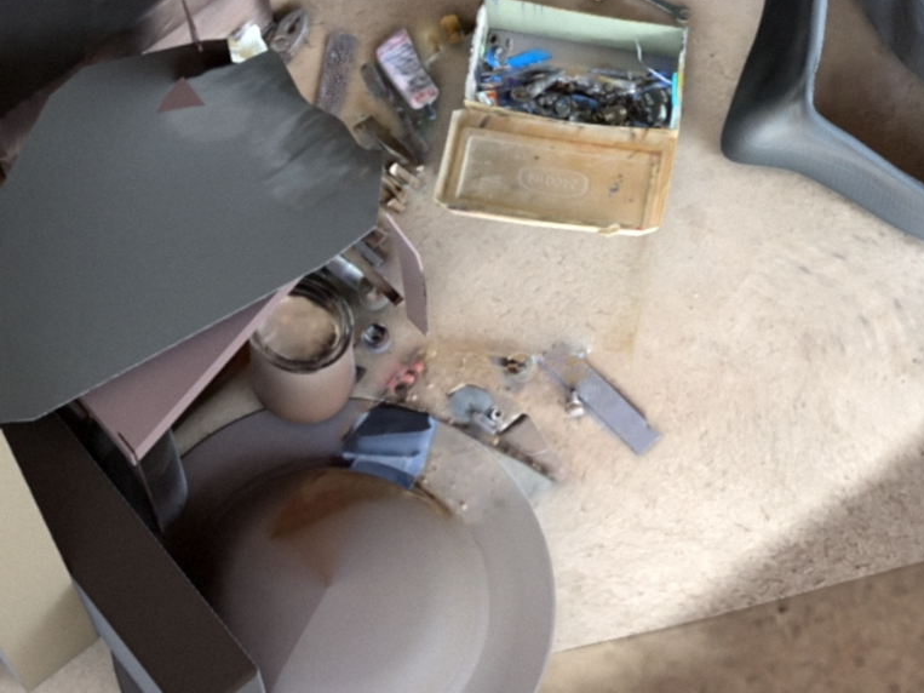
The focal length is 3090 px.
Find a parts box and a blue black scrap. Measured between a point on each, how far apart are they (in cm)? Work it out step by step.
Parts box: at (524, 182), depth ≈ 442.0 cm
Blue black scrap: at (373, 439), depth ≈ 435.7 cm
Gap across the image ≈ 41.8 cm
Depth gap = 442.0 - 435.7 = 6.3 cm
Total distance = sqrt(gap across the image^2 + depth gap^2) = sqrt(41.8^2 + 6.3^2) = 42.3 cm
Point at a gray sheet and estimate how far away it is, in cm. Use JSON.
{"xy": [155, 228], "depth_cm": 407.1}
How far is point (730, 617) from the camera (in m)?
4.30
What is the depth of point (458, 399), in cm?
439.2
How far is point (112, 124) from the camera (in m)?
4.16
